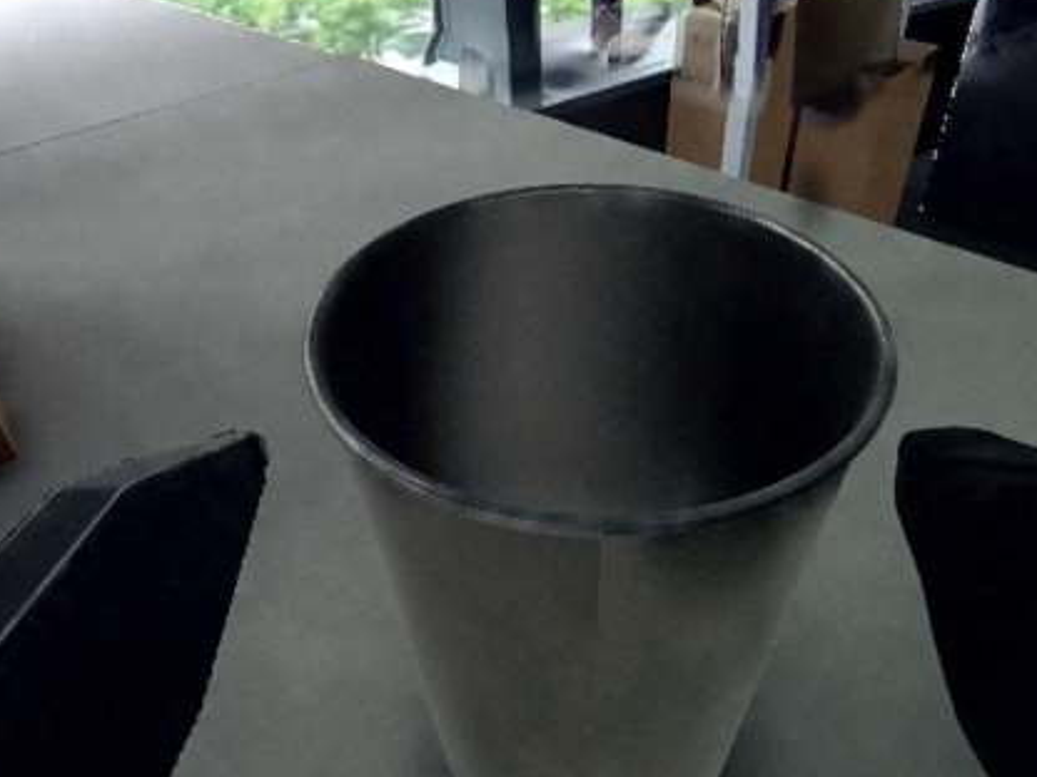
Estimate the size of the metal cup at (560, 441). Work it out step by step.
True size ≈ 7.3 cm
Edges: (433, 716), (677, 192)
Size in the image = √((677 - 433)² + (716 - 192)²) = 578 px
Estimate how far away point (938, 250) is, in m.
0.262
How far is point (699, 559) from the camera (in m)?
0.068
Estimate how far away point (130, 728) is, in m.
0.068
